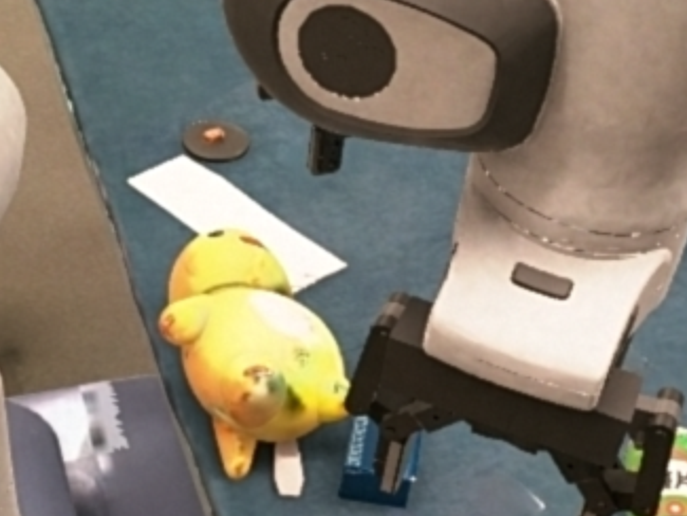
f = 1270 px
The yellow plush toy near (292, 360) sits 37.5 in from the camera.
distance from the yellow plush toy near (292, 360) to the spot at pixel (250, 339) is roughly 1.4 in
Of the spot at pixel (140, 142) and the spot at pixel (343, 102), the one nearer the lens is the spot at pixel (343, 102).
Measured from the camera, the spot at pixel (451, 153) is 52.4 in away.
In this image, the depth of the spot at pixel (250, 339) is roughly 37.6 in.
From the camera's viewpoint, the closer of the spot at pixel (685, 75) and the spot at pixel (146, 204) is the spot at pixel (685, 75).
